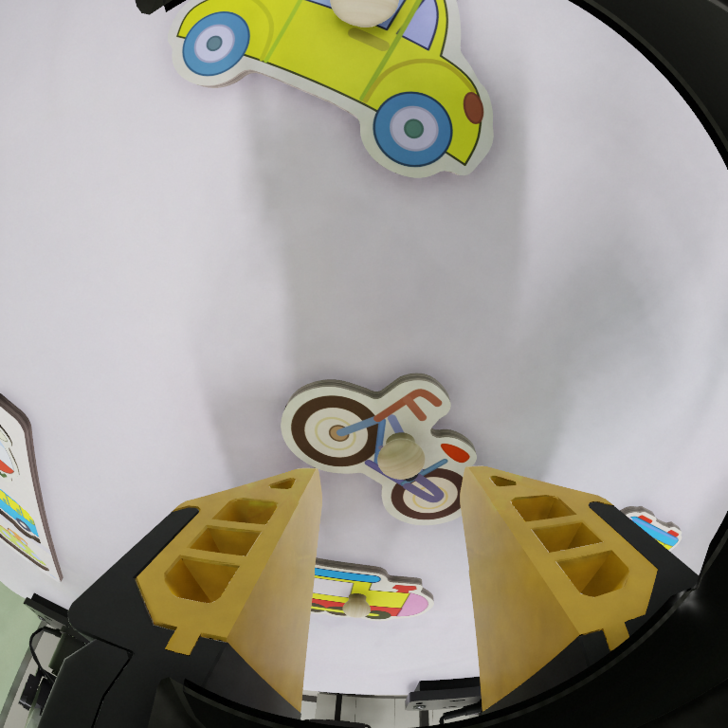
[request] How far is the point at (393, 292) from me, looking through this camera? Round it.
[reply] It's about 0.09 meters away.
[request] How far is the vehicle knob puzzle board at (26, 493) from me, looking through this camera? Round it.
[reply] It's about 0.14 meters away.
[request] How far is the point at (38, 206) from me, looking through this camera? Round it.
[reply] It's about 0.08 meters away.
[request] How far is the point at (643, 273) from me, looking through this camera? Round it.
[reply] It's about 0.08 meters away.
